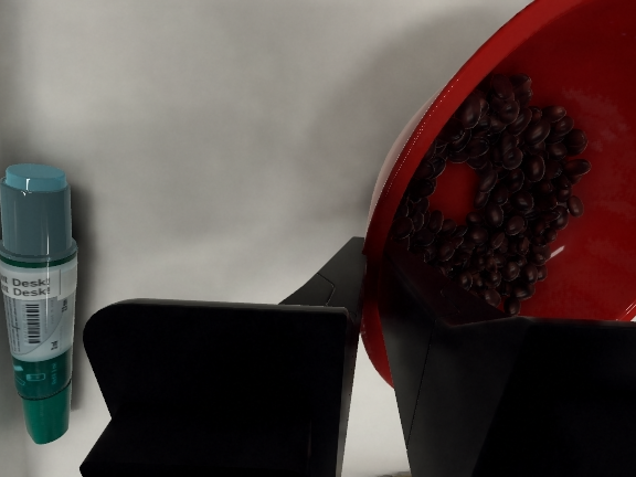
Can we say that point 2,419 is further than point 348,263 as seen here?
Yes

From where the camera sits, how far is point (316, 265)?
0.190 meters

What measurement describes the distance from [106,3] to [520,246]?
0.192 meters

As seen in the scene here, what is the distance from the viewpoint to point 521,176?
147 mm

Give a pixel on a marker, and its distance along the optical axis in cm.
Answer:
(30, 262), 12.8 cm

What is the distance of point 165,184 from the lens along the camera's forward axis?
15.0 cm

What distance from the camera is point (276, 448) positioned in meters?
0.038

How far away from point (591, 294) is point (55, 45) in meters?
0.248

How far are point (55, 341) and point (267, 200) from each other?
10.5 cm

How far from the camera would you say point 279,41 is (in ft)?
0.451

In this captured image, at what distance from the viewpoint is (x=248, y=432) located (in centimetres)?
3.9

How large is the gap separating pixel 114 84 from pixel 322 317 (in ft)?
0.449

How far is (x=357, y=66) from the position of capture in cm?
15.0

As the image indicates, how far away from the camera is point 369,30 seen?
0.474 feet

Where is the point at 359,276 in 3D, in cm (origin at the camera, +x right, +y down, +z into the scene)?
(0.9, 0.8, 7.5)

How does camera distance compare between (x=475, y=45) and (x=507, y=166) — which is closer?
(x=507, y=166)

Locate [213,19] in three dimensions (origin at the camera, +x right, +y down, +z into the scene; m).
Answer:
(-0.038, -0.081, 0.129)

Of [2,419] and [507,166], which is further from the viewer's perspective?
[2,419]
